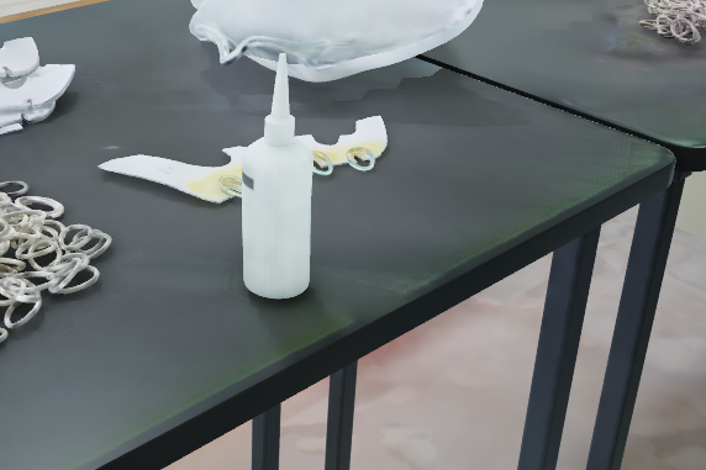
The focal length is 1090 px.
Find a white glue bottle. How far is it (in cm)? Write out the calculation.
Position in the image: (272, 249)
Endpoints: (242, 213), (311, 213)
Size in the image = 311 - 242 = 69 px
Real size ≈ 3.9 cm
Distance = focal length × real size / size in the image = 1090 × 3.9 / 69 = 61.6 cm
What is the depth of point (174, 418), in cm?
53.6
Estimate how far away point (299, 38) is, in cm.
89.0
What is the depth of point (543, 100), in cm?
92.4
